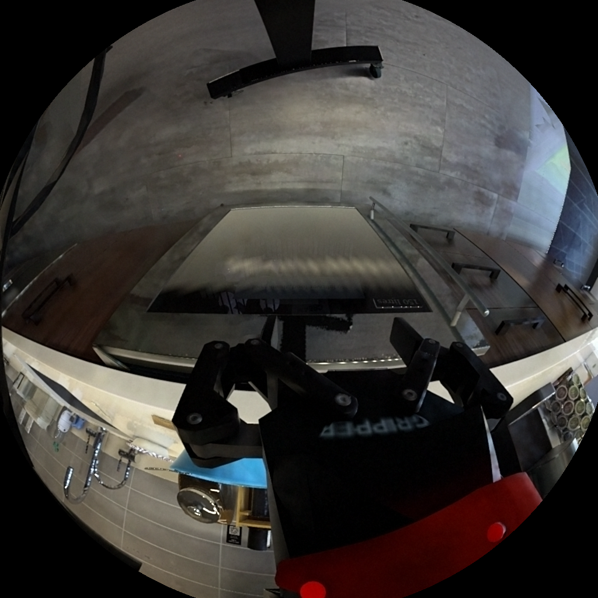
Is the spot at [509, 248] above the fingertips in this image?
Yes
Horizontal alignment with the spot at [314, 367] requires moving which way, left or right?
Left
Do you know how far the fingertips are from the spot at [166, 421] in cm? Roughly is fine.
About 27 cm
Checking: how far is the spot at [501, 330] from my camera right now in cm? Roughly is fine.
About 30 cm
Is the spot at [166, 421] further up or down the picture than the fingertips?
Down
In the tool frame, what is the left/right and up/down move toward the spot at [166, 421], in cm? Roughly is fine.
21 cm left; 17 cm down
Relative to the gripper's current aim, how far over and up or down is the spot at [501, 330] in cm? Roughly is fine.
38 cm right; 8 cm down
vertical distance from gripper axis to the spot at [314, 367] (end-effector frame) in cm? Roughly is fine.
7 cm down
